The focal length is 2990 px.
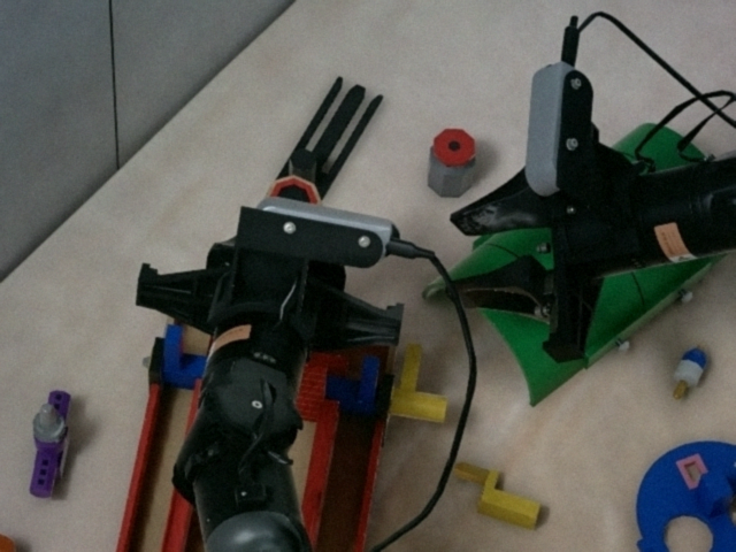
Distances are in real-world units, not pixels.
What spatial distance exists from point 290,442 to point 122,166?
18.04 inches

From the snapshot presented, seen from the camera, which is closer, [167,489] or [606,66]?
[167,489]

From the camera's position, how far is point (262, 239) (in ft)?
5.778

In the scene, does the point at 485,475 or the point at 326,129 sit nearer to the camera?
the point at 485,475

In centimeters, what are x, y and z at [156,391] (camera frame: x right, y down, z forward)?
(-13.8, 7.5, 195.0)

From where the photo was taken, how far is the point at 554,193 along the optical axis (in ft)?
5.989

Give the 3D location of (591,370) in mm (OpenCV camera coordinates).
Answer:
(151, 64, 2019)

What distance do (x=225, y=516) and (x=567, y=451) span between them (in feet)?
1.363

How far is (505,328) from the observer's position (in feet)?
6.466

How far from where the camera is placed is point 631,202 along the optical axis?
1.804 metres

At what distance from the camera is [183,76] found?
2.091 m

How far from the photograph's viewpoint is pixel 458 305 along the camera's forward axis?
177.1 centimetres

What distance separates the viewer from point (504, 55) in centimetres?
213.9

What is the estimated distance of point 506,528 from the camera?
1959 mm

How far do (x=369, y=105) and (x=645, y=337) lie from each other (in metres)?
0.259

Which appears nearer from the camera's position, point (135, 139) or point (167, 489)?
point (167, 489)

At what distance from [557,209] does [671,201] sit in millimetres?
71

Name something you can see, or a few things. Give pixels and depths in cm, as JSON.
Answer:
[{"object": "purple bar", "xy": [55, 444], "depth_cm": 193.0}, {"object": "octagonal cylinder", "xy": [452, 165], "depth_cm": 204.4}, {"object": "yellow angular block", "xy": [493, 499], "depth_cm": 195.0}, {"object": "white blue barrel", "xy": [692, 358], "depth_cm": 200.9}, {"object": "black three-pronged bracket", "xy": [309, 171], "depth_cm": 204.5}]
